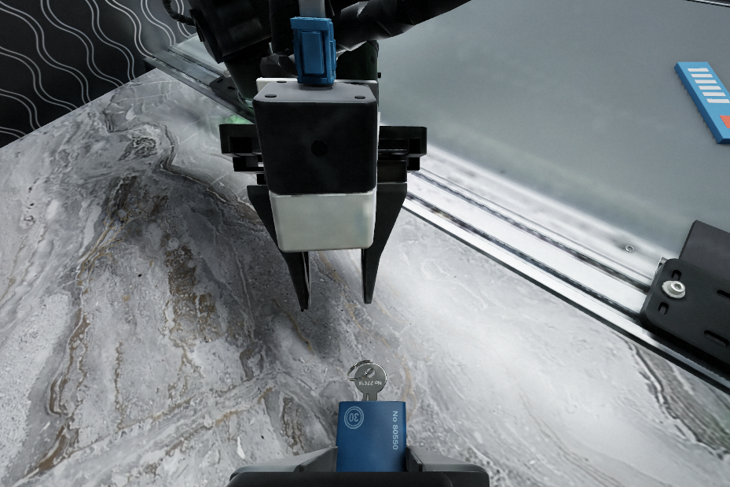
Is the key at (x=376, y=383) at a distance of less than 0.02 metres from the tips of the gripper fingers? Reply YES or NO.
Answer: NO
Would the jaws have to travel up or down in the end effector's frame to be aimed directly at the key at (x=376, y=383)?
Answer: up
